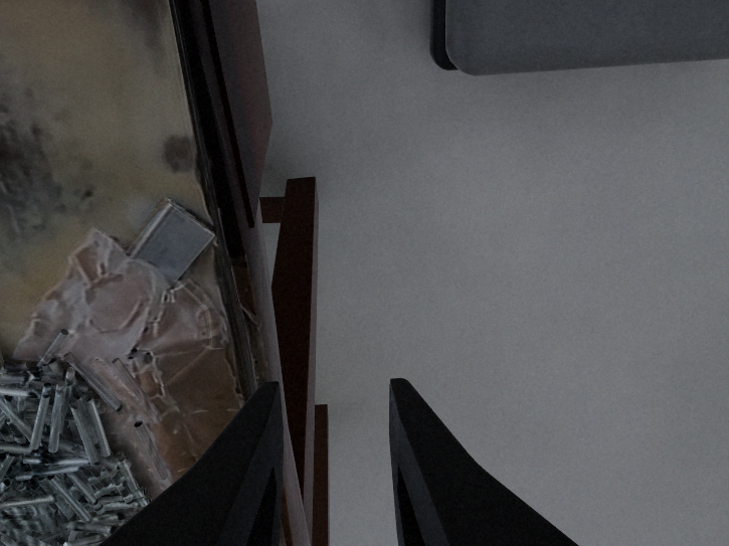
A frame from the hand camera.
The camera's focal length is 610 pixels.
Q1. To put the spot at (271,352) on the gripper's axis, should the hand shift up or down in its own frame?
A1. Down.

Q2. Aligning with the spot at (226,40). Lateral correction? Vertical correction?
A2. Left by 4.3 centimeters; up by 4.0 centimeters.

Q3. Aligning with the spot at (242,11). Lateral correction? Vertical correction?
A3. Left by 4.3 centimeters; up by 4.5 centimeters.

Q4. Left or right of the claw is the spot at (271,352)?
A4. Left.

